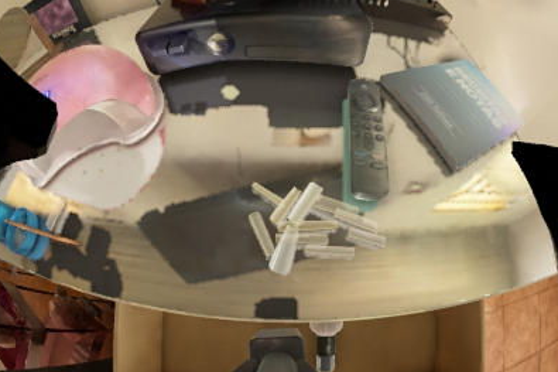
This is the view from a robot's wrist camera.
The sideways and vertical offset from the gripper's axis to the paperback book at (x=448, y=91) is 0.220 m to the right and 0.220 m up.
The fingertips would come level with the paperback book at (x=448, y=91) after a forward move of 0.167 m.
